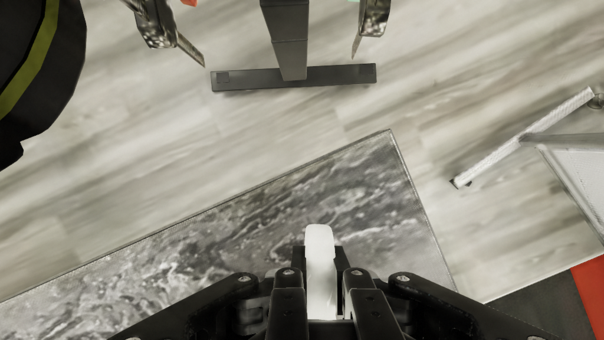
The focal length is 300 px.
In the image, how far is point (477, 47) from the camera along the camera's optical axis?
1186mm

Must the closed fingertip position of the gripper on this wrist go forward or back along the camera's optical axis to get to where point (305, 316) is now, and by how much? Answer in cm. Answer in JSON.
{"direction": "back", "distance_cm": 8.6}

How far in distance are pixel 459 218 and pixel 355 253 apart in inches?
46.02

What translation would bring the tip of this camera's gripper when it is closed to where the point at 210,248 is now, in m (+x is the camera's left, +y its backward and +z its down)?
(0.085, -0.075, 0.011)

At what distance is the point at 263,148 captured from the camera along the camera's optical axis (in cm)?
121.6

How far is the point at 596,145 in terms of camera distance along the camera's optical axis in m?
0.827

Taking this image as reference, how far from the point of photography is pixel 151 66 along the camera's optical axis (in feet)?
3.898

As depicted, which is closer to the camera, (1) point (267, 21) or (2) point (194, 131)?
(1) point (267, 21)

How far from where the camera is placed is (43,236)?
48.96 inches

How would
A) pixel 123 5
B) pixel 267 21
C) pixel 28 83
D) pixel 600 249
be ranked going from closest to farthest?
1. pixel 28 83
2. pixel 267 21
3. pixel 123 5
4. pixel 600 249

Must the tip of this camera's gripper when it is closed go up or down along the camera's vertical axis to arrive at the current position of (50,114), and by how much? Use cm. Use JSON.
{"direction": "up", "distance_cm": 5.7}

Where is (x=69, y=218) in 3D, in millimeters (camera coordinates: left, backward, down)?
(954, -1237, 198)

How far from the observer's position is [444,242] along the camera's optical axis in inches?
49.24

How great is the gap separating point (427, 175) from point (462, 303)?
121.2cm

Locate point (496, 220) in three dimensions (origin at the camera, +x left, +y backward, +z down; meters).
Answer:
(-0.803, -1.243, 0.208)

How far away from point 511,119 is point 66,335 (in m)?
1.453

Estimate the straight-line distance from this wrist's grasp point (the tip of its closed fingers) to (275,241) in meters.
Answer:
0.081

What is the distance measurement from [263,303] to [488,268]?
56.43 inches

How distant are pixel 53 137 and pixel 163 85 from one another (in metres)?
0.490

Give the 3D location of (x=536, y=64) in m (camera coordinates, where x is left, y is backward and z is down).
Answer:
(-0.928, -1.192, -0.419)

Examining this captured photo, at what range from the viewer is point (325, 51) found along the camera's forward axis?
1185 mm

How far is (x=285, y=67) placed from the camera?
34.00 inches

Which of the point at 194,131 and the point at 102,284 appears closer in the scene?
the point at 102,284

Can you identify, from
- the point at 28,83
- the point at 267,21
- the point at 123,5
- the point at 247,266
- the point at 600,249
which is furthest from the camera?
the point at 600,249

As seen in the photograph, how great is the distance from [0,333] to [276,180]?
0.269 meters

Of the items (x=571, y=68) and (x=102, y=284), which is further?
(x=571, y=68)

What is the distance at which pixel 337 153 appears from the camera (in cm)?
24.4
